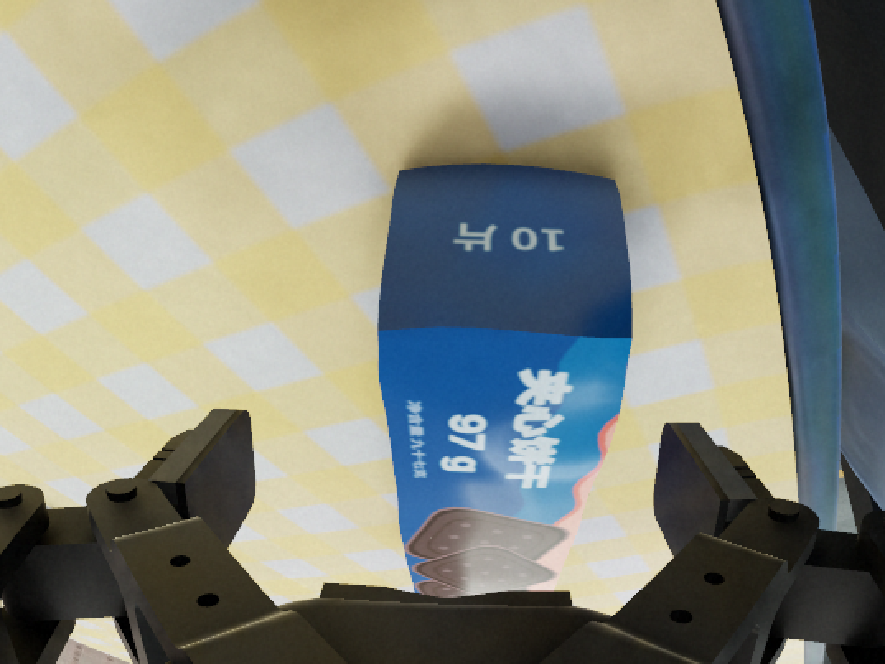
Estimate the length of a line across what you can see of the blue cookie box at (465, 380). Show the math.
Actual size ~ 4.8 cm
Endpoints: (379, 380), (626, 380)
Size in pixels = 626 - 379 = 247 px
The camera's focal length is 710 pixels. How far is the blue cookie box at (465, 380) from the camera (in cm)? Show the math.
Depth = focal length * actual size / size in pixels = 710 * 4.8 / 247 = 13.8 cm
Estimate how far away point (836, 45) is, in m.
0.425
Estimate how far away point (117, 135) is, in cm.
15.0
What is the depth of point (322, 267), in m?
0.185
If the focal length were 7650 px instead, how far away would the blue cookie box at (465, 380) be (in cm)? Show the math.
Depth = focal length * actual size / size in pixels = 7650 * 4.8 / 247 = 148.7 cm
